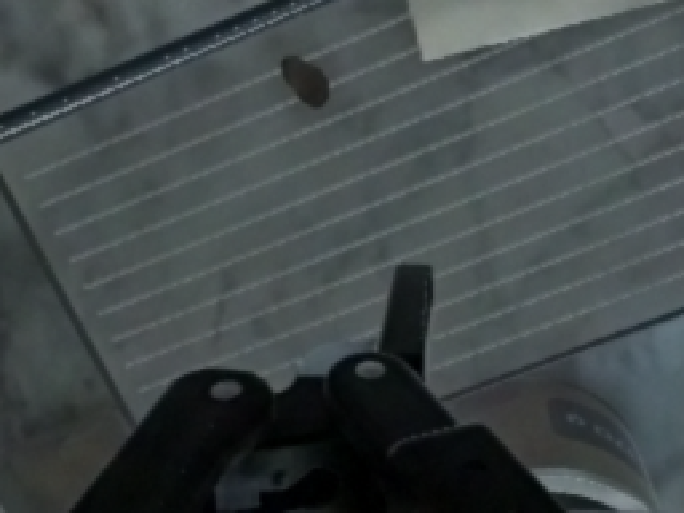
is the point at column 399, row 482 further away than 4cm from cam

yes

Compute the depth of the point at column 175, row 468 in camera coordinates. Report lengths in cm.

10.3cm

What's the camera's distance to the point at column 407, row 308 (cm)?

14.4cm

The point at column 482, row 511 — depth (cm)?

8.8cm

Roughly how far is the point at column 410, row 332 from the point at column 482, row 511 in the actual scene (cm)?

5.1cm

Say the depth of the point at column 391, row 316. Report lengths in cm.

14.1cm

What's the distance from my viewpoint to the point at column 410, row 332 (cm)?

13.6cm

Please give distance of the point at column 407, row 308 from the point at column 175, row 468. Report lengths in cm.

5.2cm

